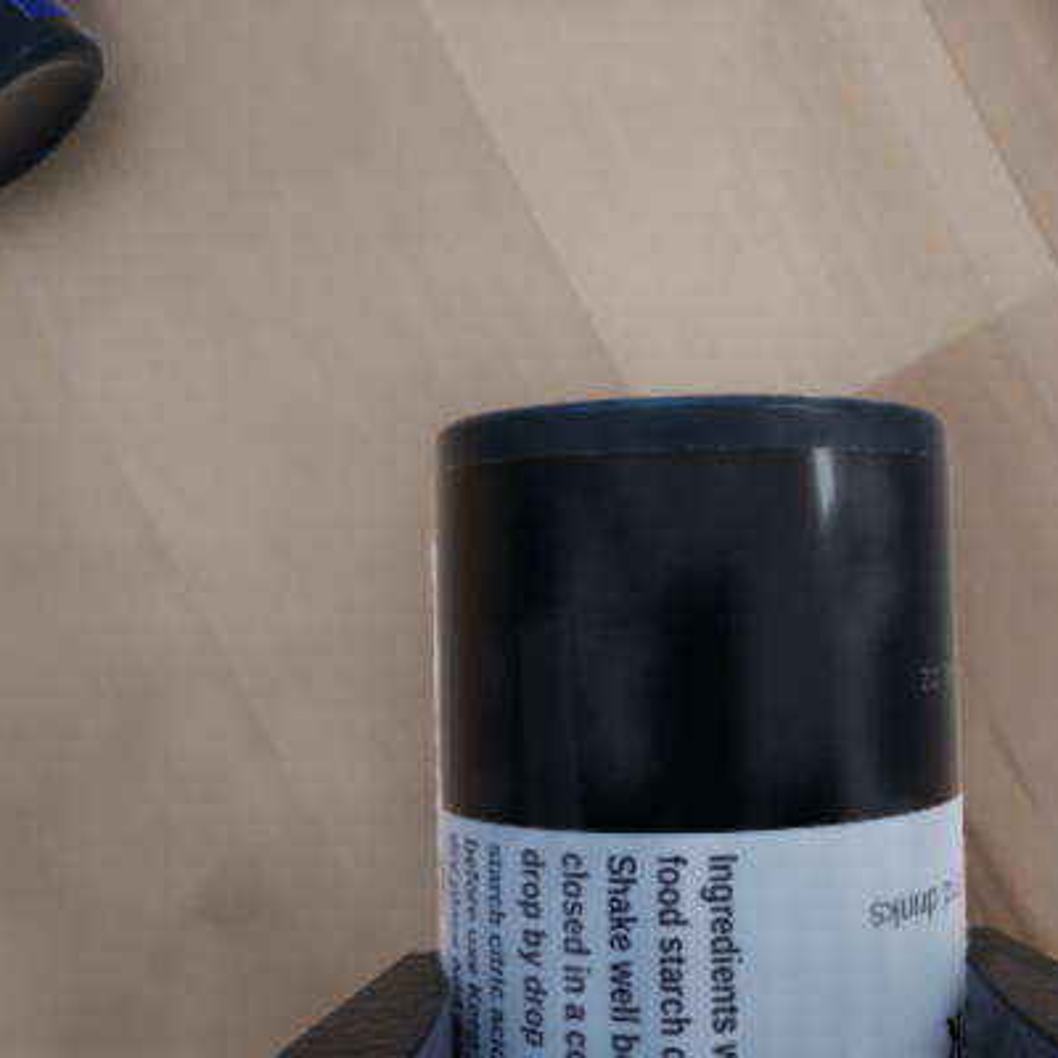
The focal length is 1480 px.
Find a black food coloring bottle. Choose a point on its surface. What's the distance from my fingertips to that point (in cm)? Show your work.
Where the fingertips would meet: pixel (700, 1023), depth: about 10.4 cm
Black food coloring bottle: pixel (749, 773), depth: about 8.4 cm
Ahead = object depth - fingertip depth = 8.4 - 10.4 = -2.0 cm
Right of the fingertips: about 0.2 cm
Down from the fingertips: about -2.1 cm
Straight-line distance = sqrt(ahead^2 + right^2 + down^2) = sqrt((-2.0)^2 + 0.2^2 + (-2.1)^2) = 2.9 cm
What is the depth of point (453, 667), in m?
0.093
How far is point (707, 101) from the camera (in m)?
0.143
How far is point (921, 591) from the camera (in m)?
0.091
